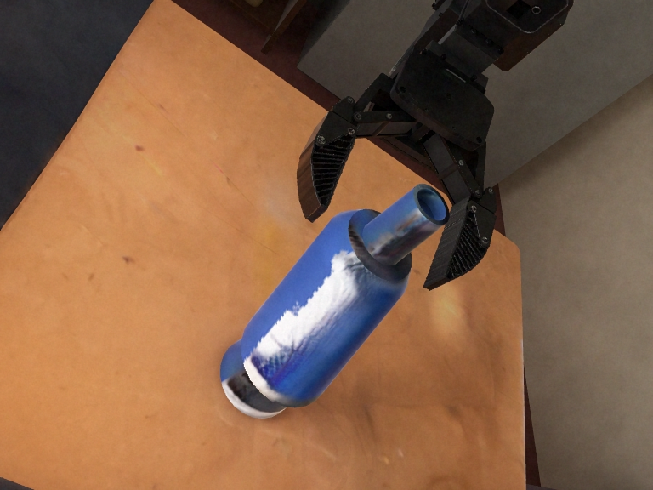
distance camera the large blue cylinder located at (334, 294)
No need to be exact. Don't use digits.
Fifteen inches.

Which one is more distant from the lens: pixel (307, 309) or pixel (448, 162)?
Pixel (448, 162).

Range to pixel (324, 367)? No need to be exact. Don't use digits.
Seventeen inches.

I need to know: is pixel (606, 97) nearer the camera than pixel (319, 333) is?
Nope.

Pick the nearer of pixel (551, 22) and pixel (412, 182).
Pixel (551, 22).

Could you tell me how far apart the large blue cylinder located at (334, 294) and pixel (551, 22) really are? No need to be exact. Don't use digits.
Nine inches.

